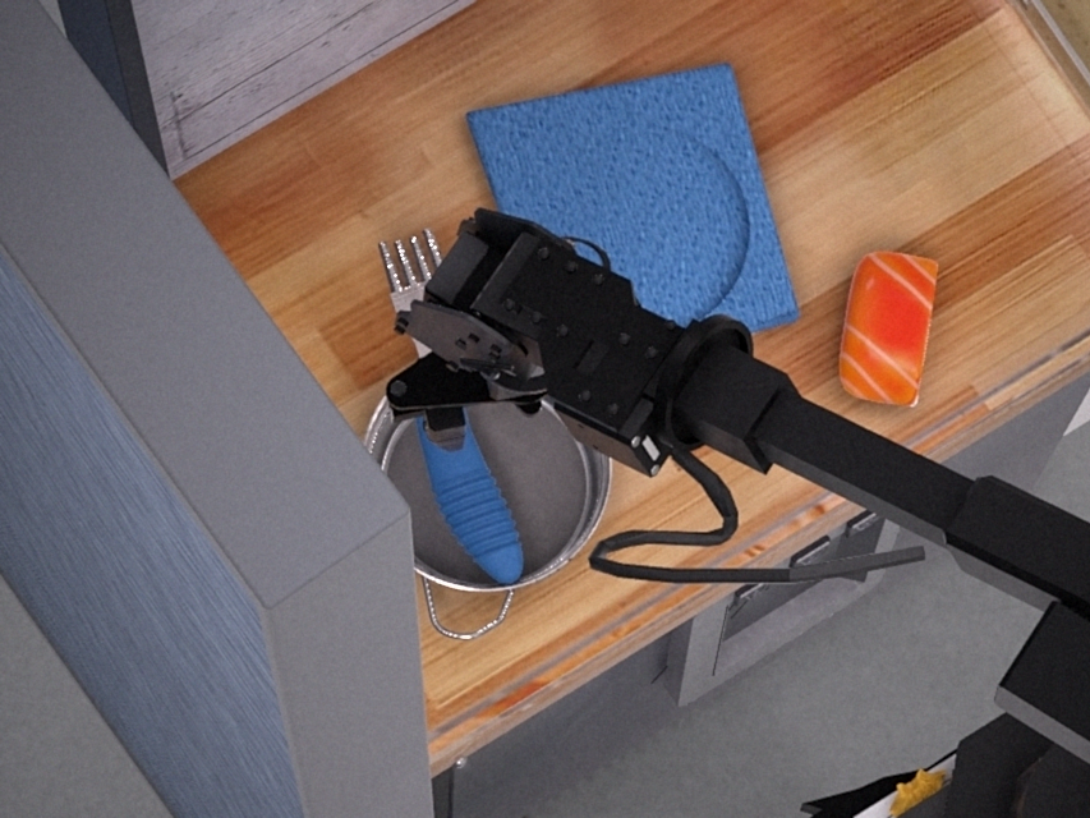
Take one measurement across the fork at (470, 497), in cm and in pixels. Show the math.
True size ≈ 2.4 cm
Opposite edges: (438, 512), (494, 487)
Size in the image = √((494 − 438)² + (512 − 487)²) = 61 px
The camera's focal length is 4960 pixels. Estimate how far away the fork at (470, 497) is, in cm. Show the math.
Depth = focal length × true size / size in the image = 4960 × 2.4 / 61 = 195.1 cm
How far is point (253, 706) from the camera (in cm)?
159.8
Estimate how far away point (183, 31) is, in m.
1.871
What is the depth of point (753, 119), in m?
2.040
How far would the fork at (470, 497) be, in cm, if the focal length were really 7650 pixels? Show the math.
Depth = focal length × true size / size in the image = 7650 × 2.4 / 61 = 301.0 cm
